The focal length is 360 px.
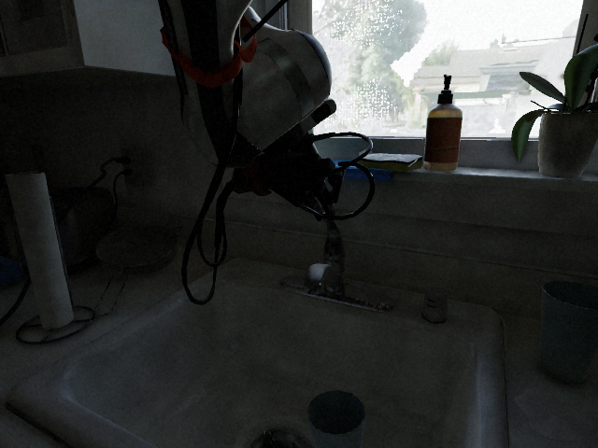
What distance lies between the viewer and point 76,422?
1.435ft

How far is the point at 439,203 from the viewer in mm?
717

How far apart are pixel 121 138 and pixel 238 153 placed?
92.7 cm

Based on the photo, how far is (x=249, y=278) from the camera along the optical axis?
0.84 metres

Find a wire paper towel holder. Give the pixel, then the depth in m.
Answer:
(41, 343), 0.615 m

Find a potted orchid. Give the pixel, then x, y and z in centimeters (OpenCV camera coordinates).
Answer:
[566, 128], at (43.8, -15.7, 58.2)

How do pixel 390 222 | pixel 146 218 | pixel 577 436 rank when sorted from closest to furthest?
1. pixel 577 436
2. pixel 390 222
3. pixel 146 218

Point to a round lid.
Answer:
(120, 252)

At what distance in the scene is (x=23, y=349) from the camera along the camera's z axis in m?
0.60

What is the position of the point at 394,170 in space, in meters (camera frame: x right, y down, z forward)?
(0.193, -0.108, 0.716)

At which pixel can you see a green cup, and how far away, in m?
(558,325), 0.496 m

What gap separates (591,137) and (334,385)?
644 millimetres

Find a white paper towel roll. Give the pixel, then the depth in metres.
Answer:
(51, 294), 0.639 metres

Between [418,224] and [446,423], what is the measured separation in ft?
1.23

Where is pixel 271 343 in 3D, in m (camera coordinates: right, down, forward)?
(-0.062, 0.269, 0.803)

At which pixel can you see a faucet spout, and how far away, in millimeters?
(320, 272), 511 millimeters

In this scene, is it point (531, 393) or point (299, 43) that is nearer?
point (299, 43)

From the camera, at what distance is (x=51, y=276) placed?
2.078 ft

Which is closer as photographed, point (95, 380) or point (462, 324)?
point (95, 380)

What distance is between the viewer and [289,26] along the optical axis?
3.105 ft

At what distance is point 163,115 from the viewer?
40.17 inches

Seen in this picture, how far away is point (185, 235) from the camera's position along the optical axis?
108.9 centimetres

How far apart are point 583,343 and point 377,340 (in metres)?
0.32
